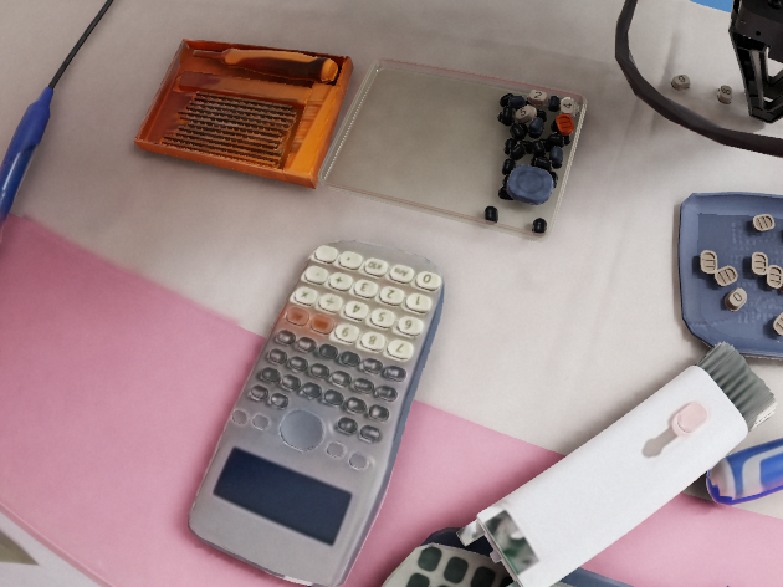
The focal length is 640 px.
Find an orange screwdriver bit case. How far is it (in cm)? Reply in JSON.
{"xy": [250, 134], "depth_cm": 35.4}
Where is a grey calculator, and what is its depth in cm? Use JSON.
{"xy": [317, 440], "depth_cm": 27.0}
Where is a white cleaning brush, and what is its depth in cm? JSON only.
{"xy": [603, 475], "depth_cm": 22.3}
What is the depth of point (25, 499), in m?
0.301
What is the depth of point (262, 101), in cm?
36.3
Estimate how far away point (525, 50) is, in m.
0.348
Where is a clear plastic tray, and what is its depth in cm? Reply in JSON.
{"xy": [448, 127], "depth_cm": 33.4}
